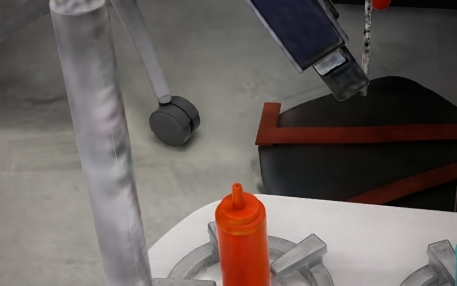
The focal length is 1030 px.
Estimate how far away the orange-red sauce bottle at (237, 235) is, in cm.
72.1
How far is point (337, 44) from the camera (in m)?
0.555
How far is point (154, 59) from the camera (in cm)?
162.0
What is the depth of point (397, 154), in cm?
146.6
